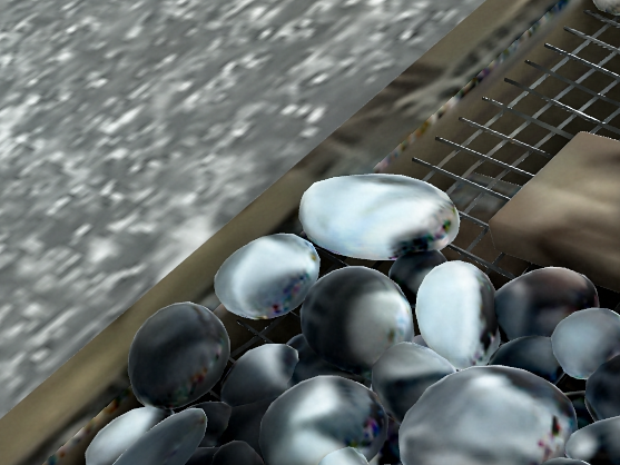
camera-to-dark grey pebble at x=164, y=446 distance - 0.279 m.
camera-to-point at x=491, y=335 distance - 0.284 m.
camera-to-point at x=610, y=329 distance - 0.274 m.
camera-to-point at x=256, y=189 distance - 0.450 m.
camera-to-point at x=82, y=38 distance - 0.564 m.
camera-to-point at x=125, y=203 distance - 0.466 m.
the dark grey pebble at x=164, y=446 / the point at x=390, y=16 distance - 0.263 m.
